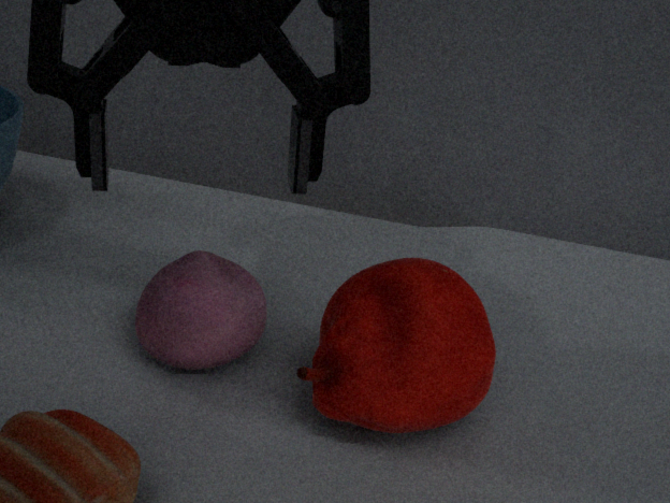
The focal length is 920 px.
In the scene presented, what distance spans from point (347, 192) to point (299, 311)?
0.583 feet

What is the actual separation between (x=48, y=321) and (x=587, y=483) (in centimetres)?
28.3

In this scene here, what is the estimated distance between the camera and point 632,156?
61.2 cm

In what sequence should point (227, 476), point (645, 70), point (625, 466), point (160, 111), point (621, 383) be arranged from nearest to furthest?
point (227, 476) < point (625, 466) < point (621, 383) < point (645, 70) < point (160, 111)

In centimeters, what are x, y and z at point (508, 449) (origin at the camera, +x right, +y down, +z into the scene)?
(8.0, 9.1, 41.9)

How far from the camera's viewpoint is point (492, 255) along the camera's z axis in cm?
61.2

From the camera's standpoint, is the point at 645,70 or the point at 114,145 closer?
the point at 645,70

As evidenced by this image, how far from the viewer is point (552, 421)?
1.453 feet

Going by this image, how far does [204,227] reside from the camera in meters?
0.611

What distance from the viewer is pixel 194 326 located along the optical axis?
439 mm

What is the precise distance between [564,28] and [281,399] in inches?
12.30

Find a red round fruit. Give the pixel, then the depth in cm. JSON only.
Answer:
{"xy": [390, 348], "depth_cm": 39.5}

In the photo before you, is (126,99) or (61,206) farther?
(126,99)

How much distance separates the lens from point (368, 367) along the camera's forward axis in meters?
0.392

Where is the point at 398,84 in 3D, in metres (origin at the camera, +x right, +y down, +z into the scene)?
(0.043, -0.114, 0.635)

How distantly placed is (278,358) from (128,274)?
123mm

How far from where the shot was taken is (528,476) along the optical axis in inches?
15.85

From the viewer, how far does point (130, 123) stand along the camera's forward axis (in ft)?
2.303
